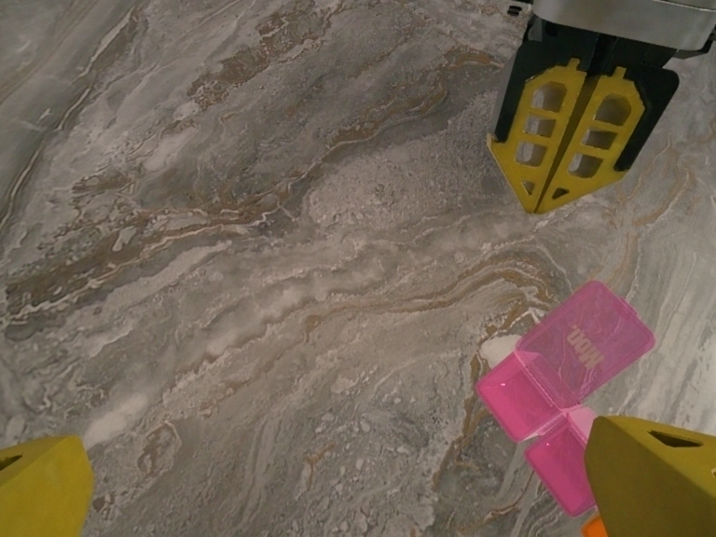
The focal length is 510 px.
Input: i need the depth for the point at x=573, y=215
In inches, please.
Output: 10.7 in
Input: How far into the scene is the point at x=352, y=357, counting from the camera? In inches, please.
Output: 9.4 in
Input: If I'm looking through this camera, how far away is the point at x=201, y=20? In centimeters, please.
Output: 35.4 cm
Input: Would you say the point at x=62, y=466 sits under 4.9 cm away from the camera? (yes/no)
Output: no
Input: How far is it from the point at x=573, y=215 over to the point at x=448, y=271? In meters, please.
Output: 0.076 m
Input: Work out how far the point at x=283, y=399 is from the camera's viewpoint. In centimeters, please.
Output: 23.1 cm
